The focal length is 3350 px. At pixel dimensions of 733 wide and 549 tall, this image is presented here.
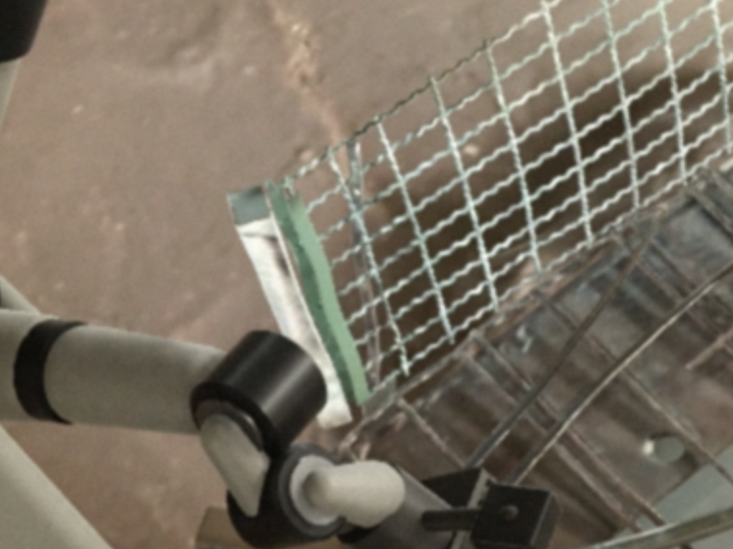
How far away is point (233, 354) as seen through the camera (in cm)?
195.2

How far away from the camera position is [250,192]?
6.300ft

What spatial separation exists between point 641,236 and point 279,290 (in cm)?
36.7

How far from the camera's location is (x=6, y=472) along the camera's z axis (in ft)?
10.033

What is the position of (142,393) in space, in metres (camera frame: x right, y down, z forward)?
(-0.133, 0.070, 1.984)

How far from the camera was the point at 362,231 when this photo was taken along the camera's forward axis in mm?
2033

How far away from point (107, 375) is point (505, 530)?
259mm

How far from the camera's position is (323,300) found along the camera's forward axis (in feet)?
6.733

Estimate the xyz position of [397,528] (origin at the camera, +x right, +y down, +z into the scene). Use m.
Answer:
(0.018, 0.150, 1.977)

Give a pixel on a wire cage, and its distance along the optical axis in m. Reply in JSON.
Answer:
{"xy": [275, 267], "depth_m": 1.971}

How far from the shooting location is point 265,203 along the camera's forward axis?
193.9 cm

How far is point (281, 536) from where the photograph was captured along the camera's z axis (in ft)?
6.363

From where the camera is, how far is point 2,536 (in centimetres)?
302.2
